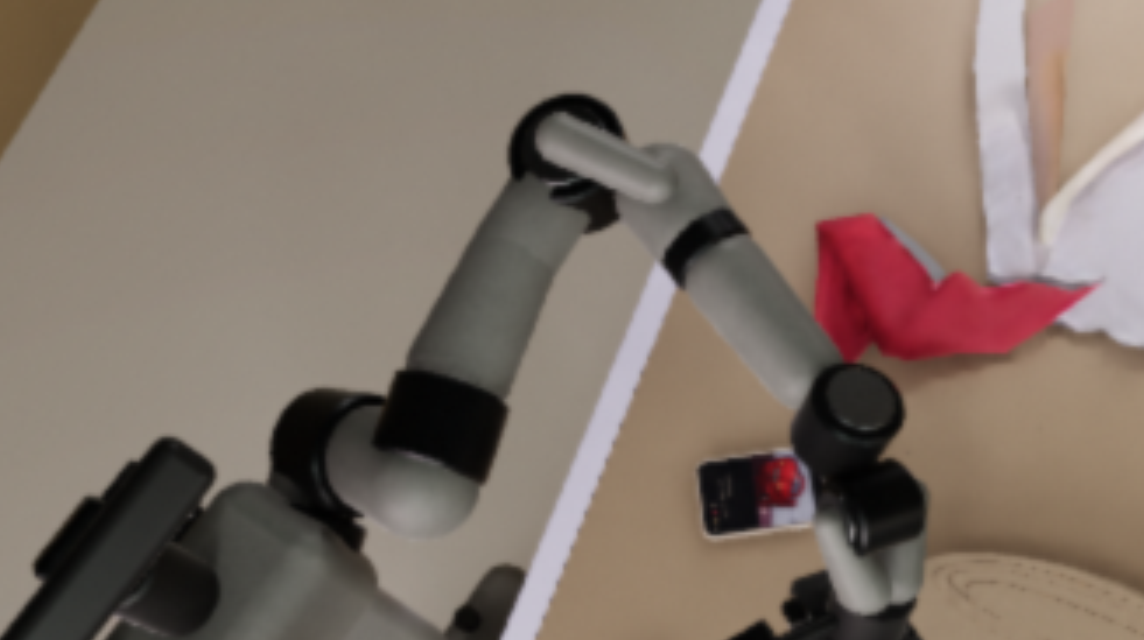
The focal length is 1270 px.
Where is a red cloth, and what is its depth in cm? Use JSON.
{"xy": [869, 288], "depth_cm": 123.9}
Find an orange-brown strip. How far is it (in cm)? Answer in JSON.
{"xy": [1051, 68], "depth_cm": 131.7}
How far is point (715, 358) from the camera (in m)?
1.27
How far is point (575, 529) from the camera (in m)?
1.23
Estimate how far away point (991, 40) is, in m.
1.32
